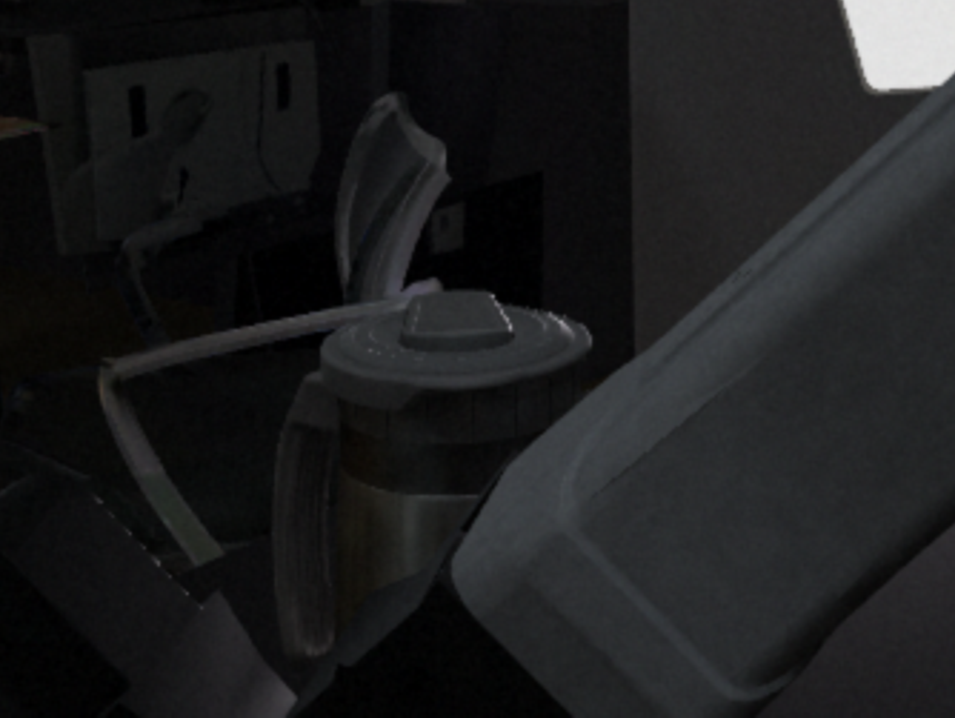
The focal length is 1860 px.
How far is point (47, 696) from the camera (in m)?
0.34
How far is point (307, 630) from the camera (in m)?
0.66
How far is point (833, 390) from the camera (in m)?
0.31
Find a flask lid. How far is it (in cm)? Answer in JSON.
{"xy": [398, 361], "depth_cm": 57.0}
